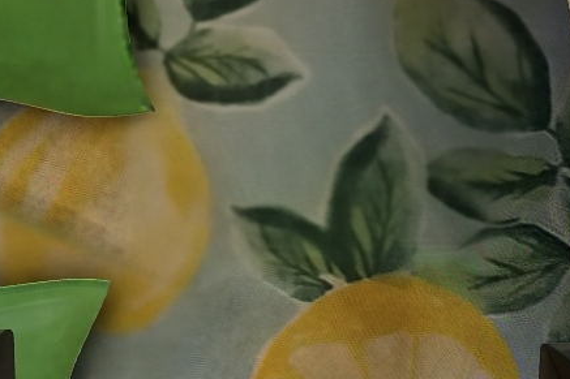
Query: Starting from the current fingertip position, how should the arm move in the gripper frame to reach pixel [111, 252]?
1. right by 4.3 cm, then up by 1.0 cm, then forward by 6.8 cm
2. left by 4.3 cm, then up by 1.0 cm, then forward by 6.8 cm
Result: 2. left by 4.3 cm, then up by 1.0 cm, then forward by 6.8 cm
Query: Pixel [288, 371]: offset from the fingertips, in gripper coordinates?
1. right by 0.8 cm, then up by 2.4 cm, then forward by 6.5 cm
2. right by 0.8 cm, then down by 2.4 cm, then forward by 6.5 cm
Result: 2. right by 0.8 cm, then down by 2.4 cm, then forward by 6.5 cm
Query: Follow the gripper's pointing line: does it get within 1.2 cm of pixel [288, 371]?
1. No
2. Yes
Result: 1. No
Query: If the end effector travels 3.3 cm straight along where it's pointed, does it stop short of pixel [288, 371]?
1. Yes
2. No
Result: 1. Yes
